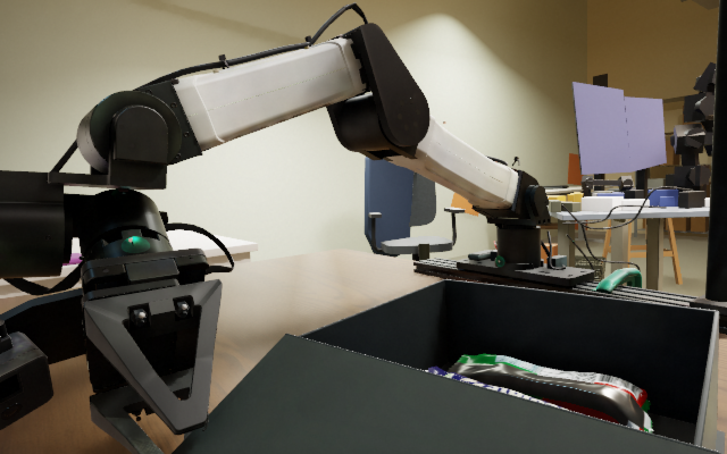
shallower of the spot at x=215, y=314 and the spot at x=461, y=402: spot at x=461, y=402
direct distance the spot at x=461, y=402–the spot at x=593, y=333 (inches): 7.5
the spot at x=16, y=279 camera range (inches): 12.6
